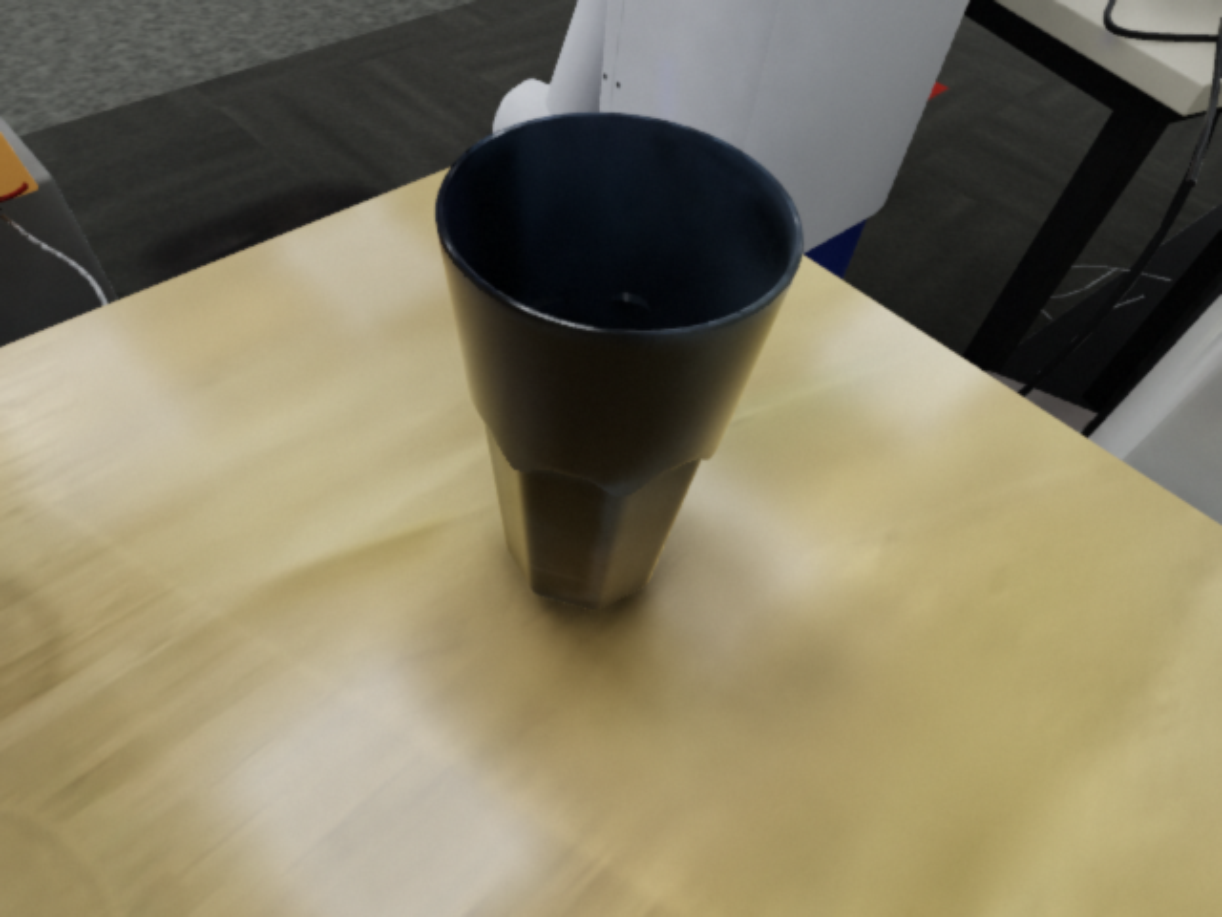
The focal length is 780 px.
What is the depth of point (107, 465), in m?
0.265
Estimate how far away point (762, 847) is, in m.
0.209
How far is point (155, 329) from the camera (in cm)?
30.6
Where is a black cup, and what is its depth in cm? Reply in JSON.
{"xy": [642, 339], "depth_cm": 13.8}
